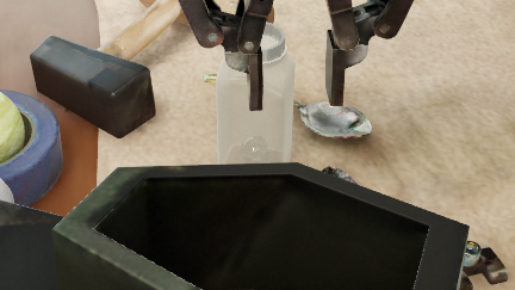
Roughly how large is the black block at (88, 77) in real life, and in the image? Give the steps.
Actual size ≈ 10.3 cm
Edge pixels: (35, 47), (154, 115)
Size in pixels = √((154 - 35)² + (115 - 47)²) = 137 px
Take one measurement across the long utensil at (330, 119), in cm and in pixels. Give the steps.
Actual size ≈ 4.9 cm
Edge pixels: (300, 115), (370, 125)
Size in pixels = √((370 - 300)² + (125 - 115)²) = 71 px
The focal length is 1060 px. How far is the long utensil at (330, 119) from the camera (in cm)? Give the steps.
Distance from the camera = focal length · actual size / size in pixels = 1060 · 4.9 / 71 = 73.2 cm
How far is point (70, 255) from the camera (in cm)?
21.5
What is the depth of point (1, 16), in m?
0.880
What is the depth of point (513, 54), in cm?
81.2
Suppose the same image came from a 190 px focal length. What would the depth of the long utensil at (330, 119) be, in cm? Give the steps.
Distance from the camera = focal length · actual size / size in pixels = 190 · 4.9 / 71 = 13.1 cm
